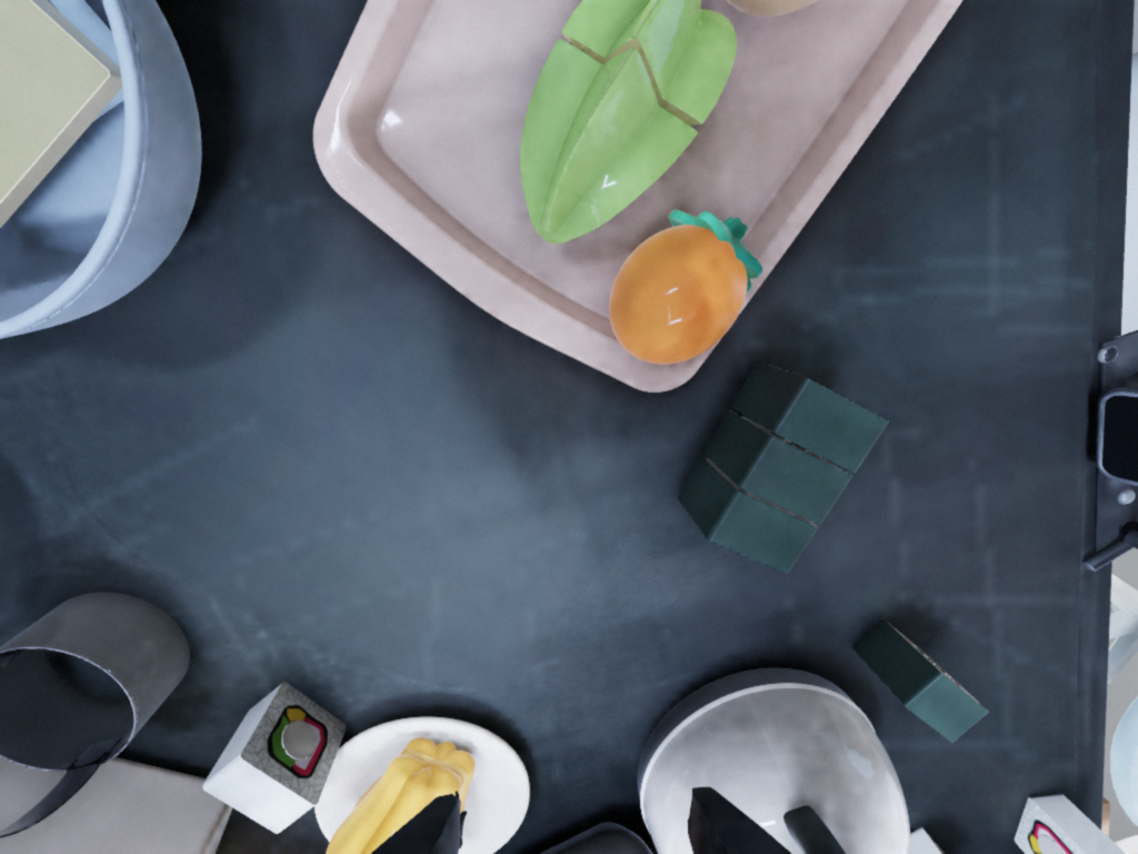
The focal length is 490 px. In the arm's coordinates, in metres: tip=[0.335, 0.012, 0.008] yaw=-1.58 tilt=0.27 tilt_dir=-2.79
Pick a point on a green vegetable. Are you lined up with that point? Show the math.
Green vegetable: at (637, 62)
Where the gripper would land: (550, 573)
Gap right in the image ≈ 0.021 m
Gap up in the image ≈ 0.176 m
Image right, in the arm's axes = (cos(yaw), sin(yaw)) = (cos(-1.58), sin(-1.58)) = (-0.009, -1.000)
Image up, in the arm's axes = (-sin(yaw), cos(yaw)) = (1.000, -0.009)
Move = gap right × image right + gap up × image up = 0.021 × (-0.009, -1.000) + 0.176 × (1.000, -0.009) = (0.176, -0.023) m
New position = tip + move = (0.335, 0.012) + (0.176, -0.023) = (0.511, -0.011) m
Length of the move = √(0.176² + (-0.023)²) = 0.177 m
Lined up (within 0.02 m)? 0.177 ≥ 0.02, so no
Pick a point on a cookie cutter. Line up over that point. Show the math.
Cookie cutter: at (42, 742)
Where the gripper would land: (550, 573)
Gap right in the image ≈ -0.197 m
Gap up in the image ≈ -0.045 m
Image right, in the arm's axes = (cos(yaw), sin(yaw)) = (cos(-1.58), sin(-1.58)) = (-0.009, -1.000)
Image up, in the arm's axes = (-sin(yaw), cos(yaw)) = (1.000, -0.009)
Move = gap right × image right + gap up × image up = -0.197 × (-0.009, -1.000) + (-0.045) × (1.000, -0.009) = (-0.043, 0.197) m
New position = tip + move = (0.335, 0.012) + (-0.043, 0.197) = (0.292, 0.209) m
Length of the move = √((-0.043)² + 0.197²) = 0.202 m
Already lined up (within 0.02 m)? 0.202 ≥ 0.02, so no
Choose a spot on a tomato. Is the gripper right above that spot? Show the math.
Tomato: at (691, 279)
Where the gripper would land: (550, 573)
Gap right in the image ≈ 0.041 m
Gap up in the image ≈ 0.123 m
Image right, in the arm's axes = (cos(yaw), sin(yaw)) = (cos(-1.58), sin(-1.58)) = (-0.009, -1.000)
Image up, in the arm's axes = (-sin(yaw), cos(yaw)) = (1.000, -0.009)
Move = gap right × image right + gap up × image up = 0.041 × (-0.009, -1.000) + 0.123 × (1.000, -0.009) = (0.123, -0.042) m
New position = tip + move = (0.335, 0.012) + (0.123, -0.042) = (0.458, -0.030) m
Length of the move = √(0.123² + (-0.042)²) = 0.130 m
Lined up (within 0.02 m)? 0.130 ≥ 0.02, so no
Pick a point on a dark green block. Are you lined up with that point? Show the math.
Dark green block: at (741, 458)
Where the gripper would land: (550, 573)
Gap right in the image ≈ 0.068 m
Gap up in the image ≈ 0.062 m
Image right, in the arm's axes = (cos(yaw), sin(yaw)) = (cos(-1.58), sin(-1.58)) = (-0.009, -1.000)
Image up, in the arm's axes = (-sin(yaw), cos(yaw)) = (1.000, -0.009)
Move = gap right × image right + gap up × image up = 0.068 × (-0.009, -1.000) + 0.062 × (1.000, -0.009) = (0.061, -0.069) m
New position = tip + move = (0.335, 0.012) + (0.061, -0.069) = (0.396, -0.057) m
Length of the move = √(0.061² + (-0.069)²) = 0.092 m
Lined up (within 0.02 m)? 0.092 ≥ 0.02, so no
